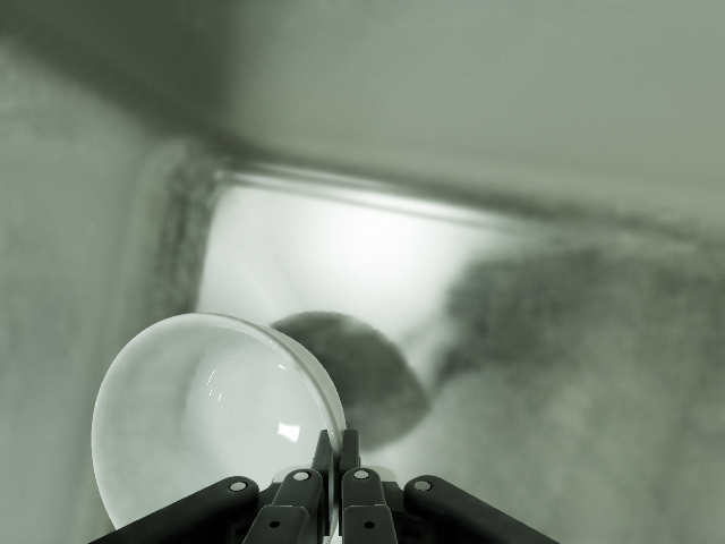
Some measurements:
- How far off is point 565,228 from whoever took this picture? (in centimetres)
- about 18 cm
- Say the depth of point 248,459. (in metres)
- about 0.21 m
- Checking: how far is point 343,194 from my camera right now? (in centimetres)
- about 22 cm
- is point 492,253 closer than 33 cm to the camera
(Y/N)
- Y
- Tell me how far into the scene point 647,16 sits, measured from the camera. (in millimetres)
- about 75 mm
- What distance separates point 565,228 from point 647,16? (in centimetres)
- about 12 cm
